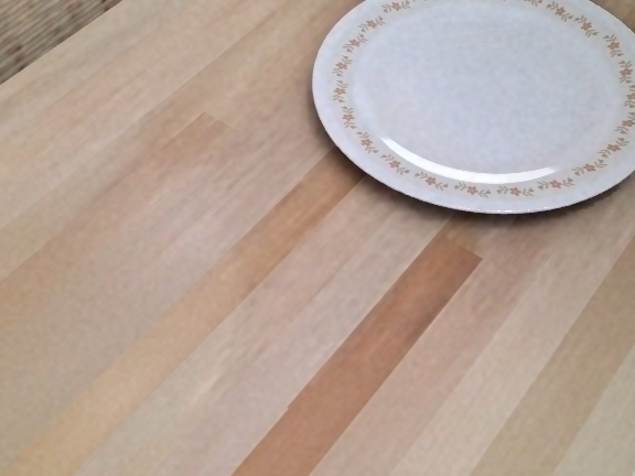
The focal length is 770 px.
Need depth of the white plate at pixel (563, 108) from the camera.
It's about 22.5 inches away.
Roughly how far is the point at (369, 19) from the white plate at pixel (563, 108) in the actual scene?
It's about 6.6 inches.
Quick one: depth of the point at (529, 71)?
Looks like 23.4 inches.
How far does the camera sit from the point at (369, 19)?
Depth: 24.4 inches.
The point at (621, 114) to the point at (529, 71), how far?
Around 3.1 inches, point to point.
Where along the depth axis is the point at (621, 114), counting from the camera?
Estimated at 21.7 inches.
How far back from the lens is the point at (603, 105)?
Roughly 22.2 inches.
